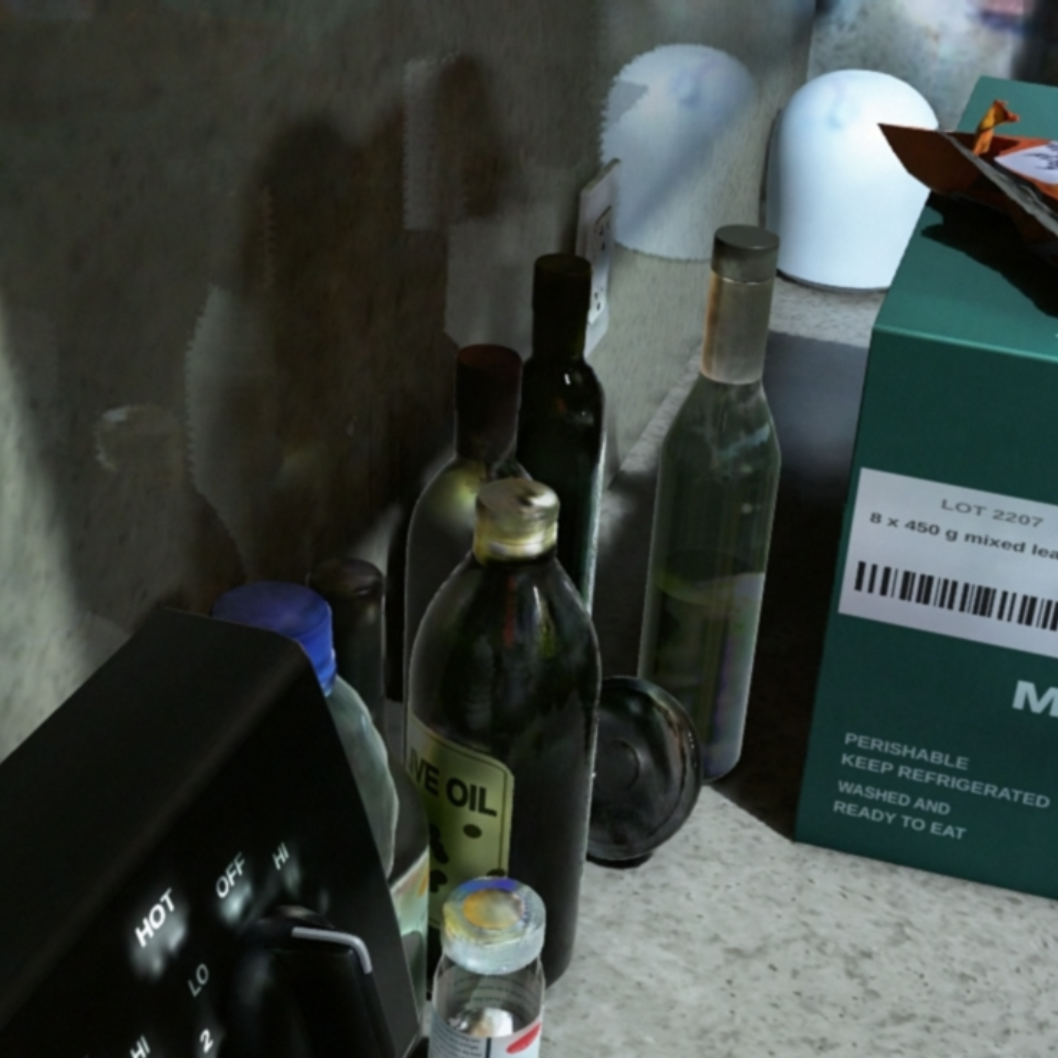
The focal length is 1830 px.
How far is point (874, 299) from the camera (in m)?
1.665
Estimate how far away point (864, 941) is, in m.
0.908
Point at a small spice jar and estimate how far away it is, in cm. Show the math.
Pixel: (490, 1051)
Edge pixels: (430, 1024), (540, 1031)
Size in the image = √((540 - 430)² + (1031 - 1024)²) = 110 px
Actual size ≈ 4.5 cm
Distance from the camera = focal length · actual size / size in the image = 1830 · 4.5 / 110 = 74.9 cm
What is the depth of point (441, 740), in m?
0.770
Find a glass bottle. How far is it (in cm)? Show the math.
Pixel: (704, 563)
Edge pixels: (653, 518), (770, 533)
Size in the image = √((770 - 653)² + (533 - 518)²) = 118 px
Actual size ≈ 6.1 cm
Distance from the camera = focal length · actual size / size in the image = 1830 · 6.1 / 118 = 94.6 cm
